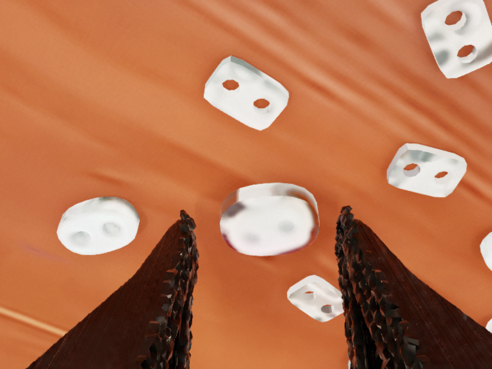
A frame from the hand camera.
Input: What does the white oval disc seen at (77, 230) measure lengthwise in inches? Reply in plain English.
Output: About 0.9 inches.
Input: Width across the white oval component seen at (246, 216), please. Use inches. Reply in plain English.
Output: Something like 1.0 inches.
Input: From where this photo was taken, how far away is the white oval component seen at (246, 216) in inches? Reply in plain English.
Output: Roughly 6.0 inches.
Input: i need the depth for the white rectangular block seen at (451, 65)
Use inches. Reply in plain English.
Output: It's about 5.0 inches away.
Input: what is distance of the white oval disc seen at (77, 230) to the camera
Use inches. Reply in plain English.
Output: Its depth is about 6.2 inches.
